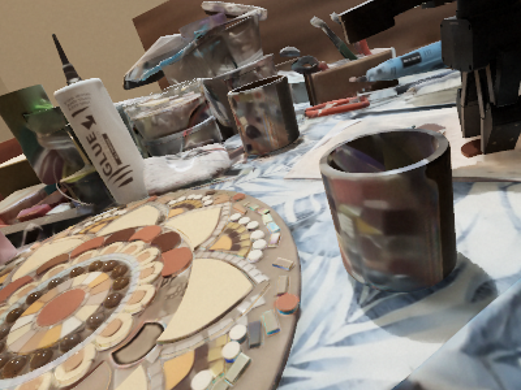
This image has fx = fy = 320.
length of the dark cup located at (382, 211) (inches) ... 5
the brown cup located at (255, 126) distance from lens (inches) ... 22
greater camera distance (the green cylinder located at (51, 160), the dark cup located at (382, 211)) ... green cylinder
